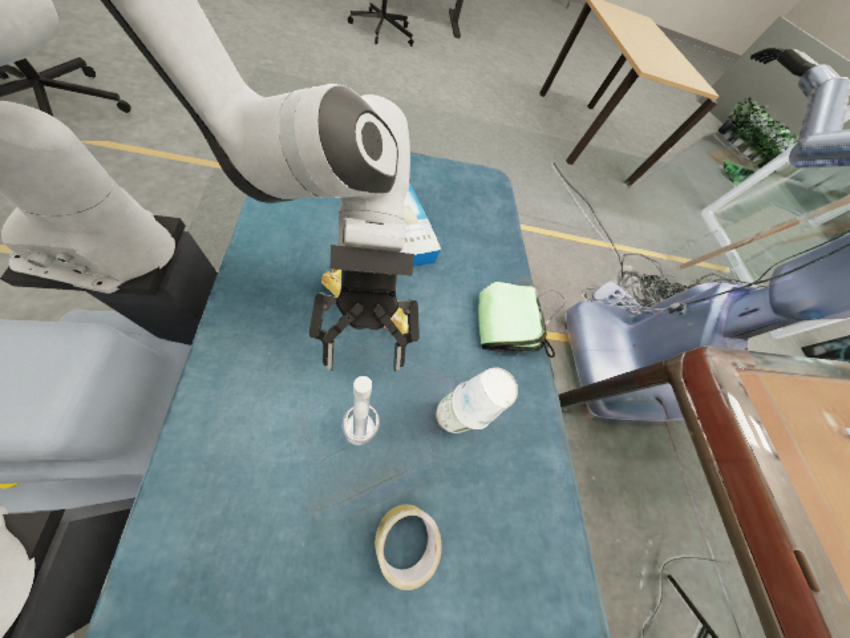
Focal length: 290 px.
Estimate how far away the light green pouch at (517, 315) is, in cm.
68.8
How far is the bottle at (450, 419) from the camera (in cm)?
46.2
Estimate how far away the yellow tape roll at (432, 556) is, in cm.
40.3
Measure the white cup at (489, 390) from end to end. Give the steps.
Actual size ≈ 10.4 cm
Edge pixels: (457, 418), (510, 373)
Size in the image = sqrt((510 - 457)^2 + (418 - 373)^2) = 70 px
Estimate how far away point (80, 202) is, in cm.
39.6
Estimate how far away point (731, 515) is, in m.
0.706
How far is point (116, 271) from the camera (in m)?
0.484
